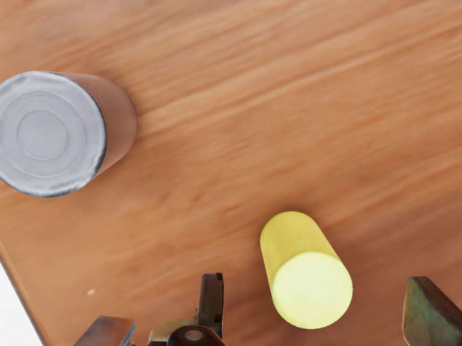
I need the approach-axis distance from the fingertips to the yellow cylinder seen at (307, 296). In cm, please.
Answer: 1.1 centimeters
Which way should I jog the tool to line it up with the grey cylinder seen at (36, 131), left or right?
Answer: left
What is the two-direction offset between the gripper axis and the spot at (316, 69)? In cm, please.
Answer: right 1.2 centimeters, up 7.5 centimeters
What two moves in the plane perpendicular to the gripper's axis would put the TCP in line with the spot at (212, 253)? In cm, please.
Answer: left 3.6 centimeters, down 1.2 centimeters
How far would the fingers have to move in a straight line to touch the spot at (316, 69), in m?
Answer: 0.106 meters
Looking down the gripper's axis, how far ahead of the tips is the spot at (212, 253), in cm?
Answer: 7.1 centimeters
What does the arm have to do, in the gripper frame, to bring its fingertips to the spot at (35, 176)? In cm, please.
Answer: left 9.4 centimeters, up 3.9 centimeters, forward 1.0 centimeters
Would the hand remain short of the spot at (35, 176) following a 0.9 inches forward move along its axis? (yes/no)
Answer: no
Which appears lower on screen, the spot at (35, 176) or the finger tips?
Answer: the finger tips
